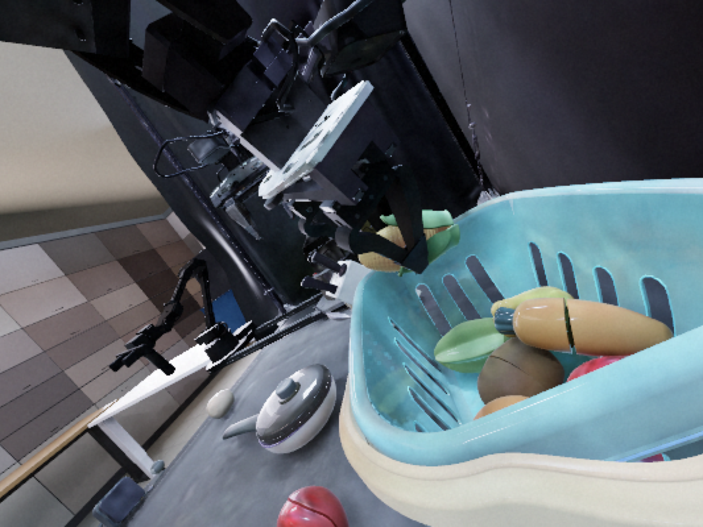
relative depth the pan lid at column 304, row 384 wrt the frying pan at column 310, row 430:
4.7 centimeters
distance camera to the orange carrot at column 562, row 327:
16.5 centimeters
pixel column 306, row 522 to the frying pan at column 310, row 430 dist:
12.6 centimeters
d(pixel column 583, row 88, the orange carrot at column 562, row 327):
23.0 centimeters
measured depth of pixel column 335, row 314:
40.8 centimeters
sensor-to-pixel column 412, row 407 distance:
15.4 centimeters
pixel column 693, row 208 observed depth:
11.6 centimeters
camera range to pixel column 526, row 328:
18.0 centimeters
